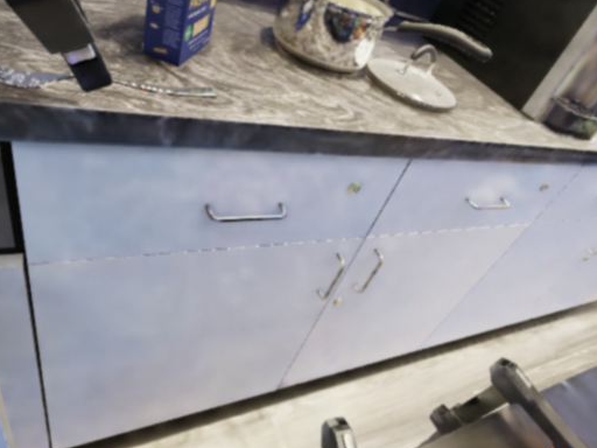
the cupboard door at (227, 312) camera range ... 711 millimetres
line length pixel (567, 46) to the cupboard door at (227, 312) ... 762 millimetres
camera depth of the silver fork at (6, 76) ... 279 millimetres
the glass pot lid at (402, 76) depth from viewpoint ... 655 millimetres
the silver saucepan at (324, 32) vs the open carton box at (168, 13) nearer camera ... The open carton box
nearer to lens (pixel (567, 46) / pixel (486, 84)) ... Pixel (567, 46)
pixel (519, 386) camera range ... 364 millimetres
pixel (285, 43)-to-pixel (42, 433) depth gap ... 152 millimetres
